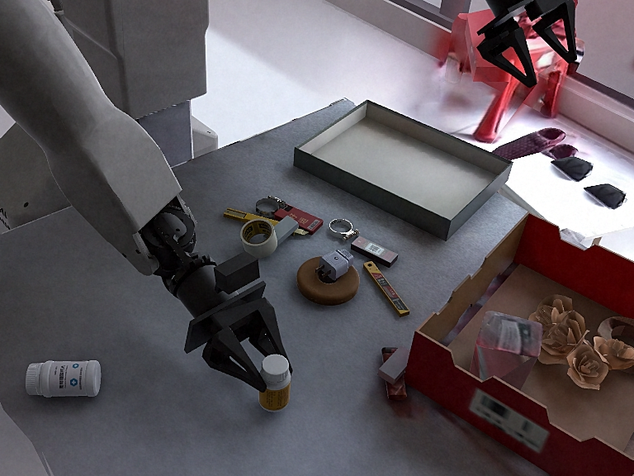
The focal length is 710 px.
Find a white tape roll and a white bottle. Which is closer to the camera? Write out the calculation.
White tape roll: pixel (264, 225), depth ~ 101.5 cm
White bottle: pixel (82, 381), depth ~ 78.9 cm
Comparison: 78.9 < 101.5
Closer to the camera: white bottle
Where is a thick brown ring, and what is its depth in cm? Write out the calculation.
Location: (306, 283)
Edge pixels: (297, 273), (357, 291)
Apparent size = sqrt((357 - 297)**2 + (291 - 273)**2) = 63 px
True size ~ 8.5 cm
Depth = focal length * true size / apparent size = 710 * 8.5 / 63 = 95.8 cm
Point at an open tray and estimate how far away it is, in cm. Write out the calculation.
Location: (371, 169)
Edge pixels: (320, 130), (484, 203)
Apparent size = sqrt((484 - 320)**2 + (203 - 130)**2) = 180 px
True size ~ 30.8 cm
Depth = focal length * true size / apparent size = 710 * 30.8 / 180 = 121.5 cm
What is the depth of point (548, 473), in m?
0.78
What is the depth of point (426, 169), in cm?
120.6
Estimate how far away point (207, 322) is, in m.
0.79
